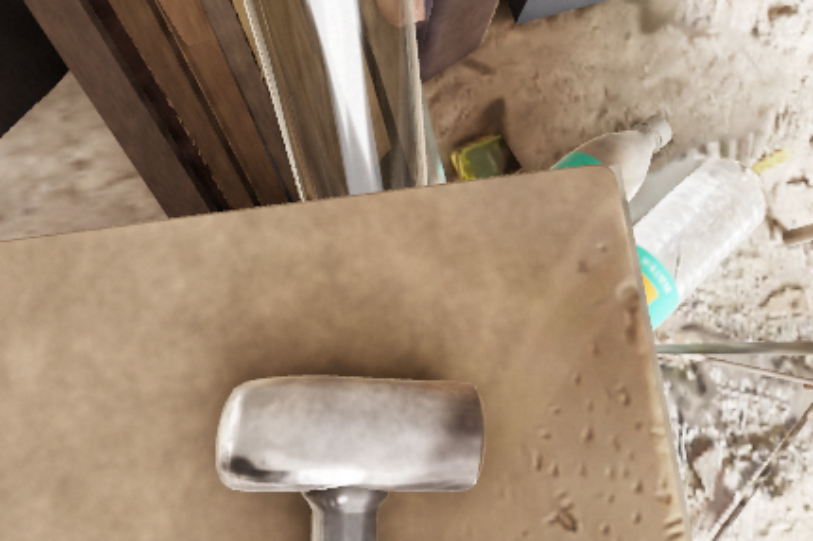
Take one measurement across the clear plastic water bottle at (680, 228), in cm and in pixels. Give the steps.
Real span ≈ 7.1 cm
Edge pixels: (656, 204), (716, 264)
Span in pixels = √((716 − 656)² + (264 − 204)²) = 85 px
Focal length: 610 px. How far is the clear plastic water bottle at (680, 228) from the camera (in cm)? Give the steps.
Depth = focal length × real span / span in pixels = 610 × 7.1 / 85 = 51.0 cm
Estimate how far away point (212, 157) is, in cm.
36.7
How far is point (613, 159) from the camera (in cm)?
51.9
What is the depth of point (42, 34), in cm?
52.8
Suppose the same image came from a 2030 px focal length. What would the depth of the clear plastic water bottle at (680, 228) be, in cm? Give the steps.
Depth = focal length × real span / span in pixels = 2030 × 7.1 / 85 = 169.6 cm
